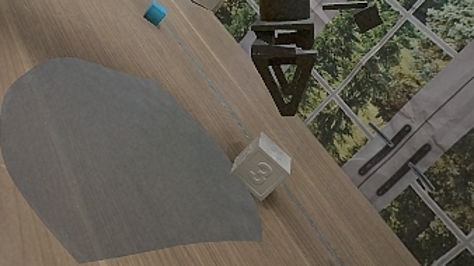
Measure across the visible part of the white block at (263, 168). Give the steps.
Real size ≈ 6.3 cm
Edges: (244, 149), (279, 184)
Size in the image = √((279 - 244)² + (184 - 149)²) = 49 px
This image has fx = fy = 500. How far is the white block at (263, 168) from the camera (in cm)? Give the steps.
Distance = focal length × real size / size in the image = 500 × 6.3 / 49 = 64.3 cm
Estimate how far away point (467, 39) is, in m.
0.827
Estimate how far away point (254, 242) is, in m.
0.515
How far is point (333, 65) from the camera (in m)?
0.984
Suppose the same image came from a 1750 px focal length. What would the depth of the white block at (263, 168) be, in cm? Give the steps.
Distance = focal length × real size / size in the image = 1750 × 6.3 / 49 = 225.0 cm
